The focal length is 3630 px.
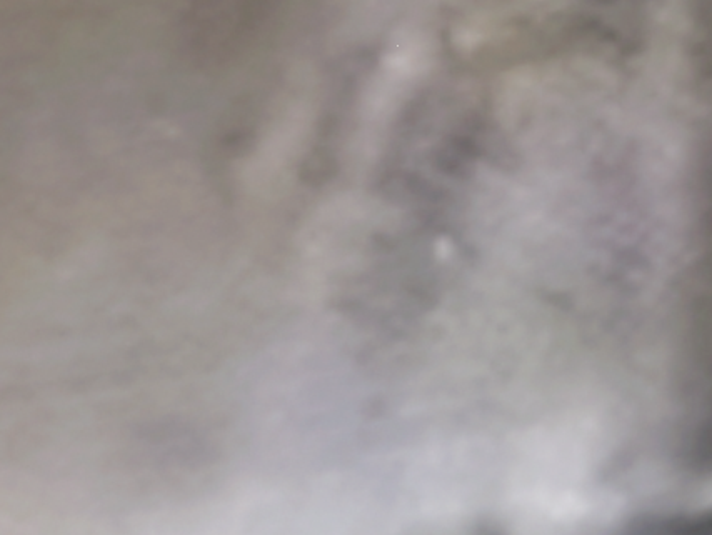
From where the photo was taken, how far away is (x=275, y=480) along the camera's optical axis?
110.1cm

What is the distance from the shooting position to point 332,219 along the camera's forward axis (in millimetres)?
1069

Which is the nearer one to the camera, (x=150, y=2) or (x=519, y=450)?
(x=150, y=2)

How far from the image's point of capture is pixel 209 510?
110.0 cm

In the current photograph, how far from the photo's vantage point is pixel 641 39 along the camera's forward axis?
3.473ft

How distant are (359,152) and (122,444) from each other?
114mm

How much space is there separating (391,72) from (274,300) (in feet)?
0.258

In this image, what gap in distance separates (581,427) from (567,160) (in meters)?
0.090

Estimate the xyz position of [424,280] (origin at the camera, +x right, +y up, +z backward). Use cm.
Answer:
(2.0, -0.4, -108.5)

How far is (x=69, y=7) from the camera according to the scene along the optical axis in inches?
40.18

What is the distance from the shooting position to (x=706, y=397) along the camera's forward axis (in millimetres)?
1120

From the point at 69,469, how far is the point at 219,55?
138 mm

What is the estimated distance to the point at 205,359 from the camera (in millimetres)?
1079

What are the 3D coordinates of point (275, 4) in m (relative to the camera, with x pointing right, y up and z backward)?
(-0.023, 0.075, -1.035)

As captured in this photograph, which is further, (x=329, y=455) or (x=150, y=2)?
(x=329, y=455)

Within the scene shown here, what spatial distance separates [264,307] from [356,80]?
0.248ft

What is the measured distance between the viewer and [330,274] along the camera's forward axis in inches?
42.40

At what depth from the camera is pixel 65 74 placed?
1.030 metres

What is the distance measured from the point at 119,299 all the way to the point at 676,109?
173 millimetres

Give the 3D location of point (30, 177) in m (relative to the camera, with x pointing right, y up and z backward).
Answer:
(-0.093, 0.026, -1.042)
